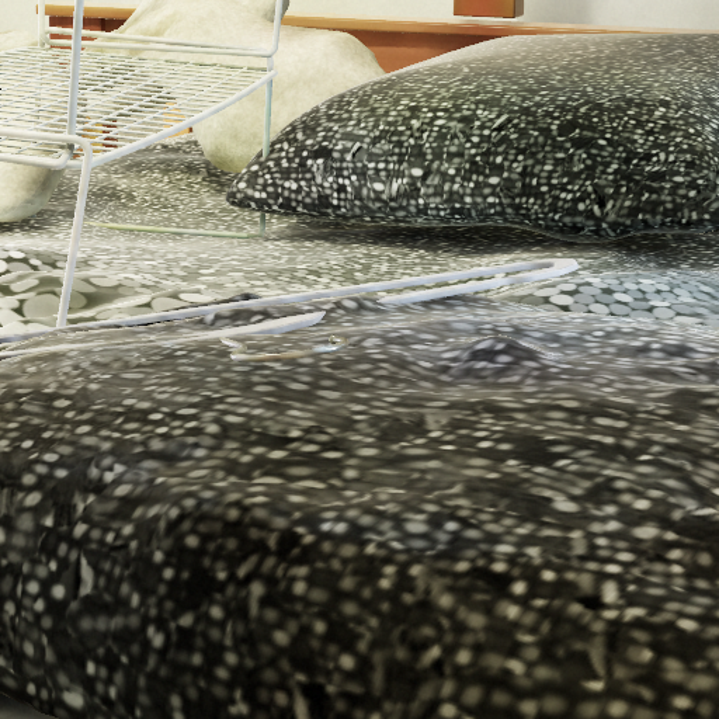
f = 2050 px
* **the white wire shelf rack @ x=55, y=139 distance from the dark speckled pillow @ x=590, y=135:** 59.5 centimetres
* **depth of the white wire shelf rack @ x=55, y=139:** 131.4 centimetres
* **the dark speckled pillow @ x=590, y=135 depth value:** 175.7 centimetres
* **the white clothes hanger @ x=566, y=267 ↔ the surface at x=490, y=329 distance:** 17.1 centimetres
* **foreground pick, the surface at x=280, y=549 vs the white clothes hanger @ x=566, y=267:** the surface at x=280, y=549
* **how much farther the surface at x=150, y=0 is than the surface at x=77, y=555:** 148.3 centimetres
